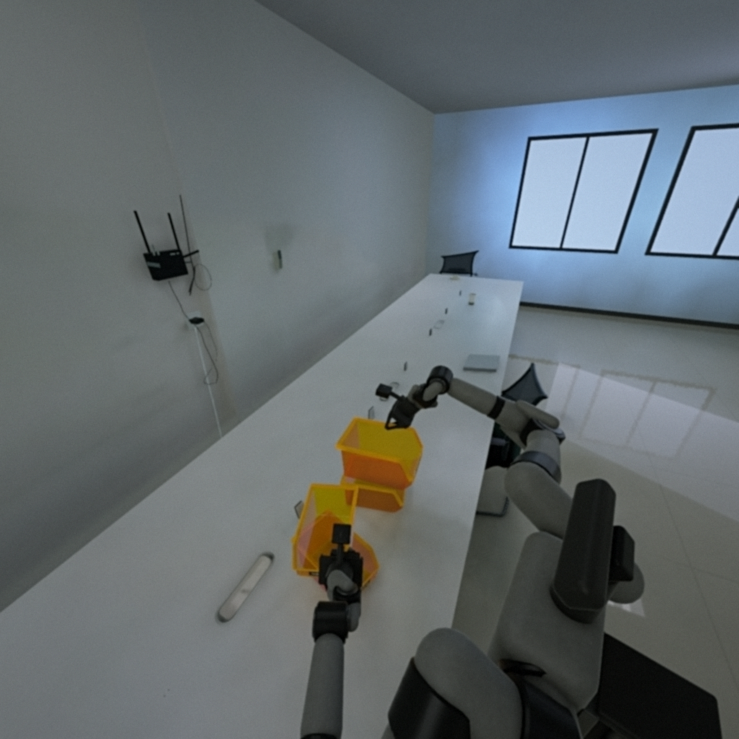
Tell me the depth offset from the spot at (677, 722) to the cable port at (229, 605).
Options: 11.6 in | 21.7 in
=> 21.7 in
Let me know the depth of the yellow-orange bin at (374, 445).
Options: 162.0 in | 43.6 in | 84.0 in | 22.6 in
=> 43.6 in
From the viewpoint of this shot, is the spot at (696, 622) under 31 in away?
Options: Yes | No
=> No
How long would a straight line from the yellow-orange bin at (374, 445) to the spot at (166, 539) be?
Options: 18.3 in | 31.3 in | 53.7 in | 10.6 in
=> 31.3 in
Distance of the spot at (493, 617) from the lens?
Options: 93.2 in | 63.0 in
=> 63.0 in
I'd like the distance from the camera to the spot at (102, 584).
Options: 40.4 in | 25.5 in
=> 40.4 in
Tell me which of the spot at (135, 623) and the spot at (592, 543) sits nearer to the lens.
Options: the spot at (135, 623) | the spot at (592, 543)
=> the spot at (592, 543)
